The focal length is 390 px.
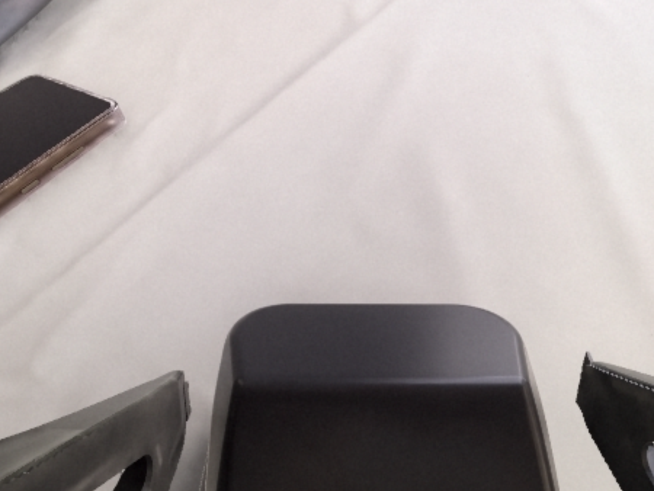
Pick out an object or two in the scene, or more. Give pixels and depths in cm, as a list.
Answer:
- smartphone [12,145]: 21.9 cm

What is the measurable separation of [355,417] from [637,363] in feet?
0.449

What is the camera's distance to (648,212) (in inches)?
7.68

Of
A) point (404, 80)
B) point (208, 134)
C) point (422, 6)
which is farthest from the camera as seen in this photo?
point (422, 6)

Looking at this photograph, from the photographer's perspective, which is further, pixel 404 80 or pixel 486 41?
pixel 486 41

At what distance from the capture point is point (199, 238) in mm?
195

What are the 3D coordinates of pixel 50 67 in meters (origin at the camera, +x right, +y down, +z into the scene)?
(-0.204, -0.132, 0.292)

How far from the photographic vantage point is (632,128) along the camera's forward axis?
0.234m

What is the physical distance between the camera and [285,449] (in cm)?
8.0

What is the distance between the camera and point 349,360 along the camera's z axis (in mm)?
92

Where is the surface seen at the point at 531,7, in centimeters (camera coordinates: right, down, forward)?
(18.2, -21.1, 33.2)

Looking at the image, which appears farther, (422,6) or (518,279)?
(422,6)

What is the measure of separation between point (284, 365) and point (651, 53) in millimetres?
367

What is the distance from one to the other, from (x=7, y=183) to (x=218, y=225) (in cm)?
10.9

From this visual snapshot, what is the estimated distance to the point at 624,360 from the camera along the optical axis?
0.152 metres

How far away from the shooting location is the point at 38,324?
17.1 centimetres

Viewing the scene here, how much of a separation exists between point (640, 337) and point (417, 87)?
19.5 centimetres

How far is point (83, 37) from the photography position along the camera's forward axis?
0.317 meters
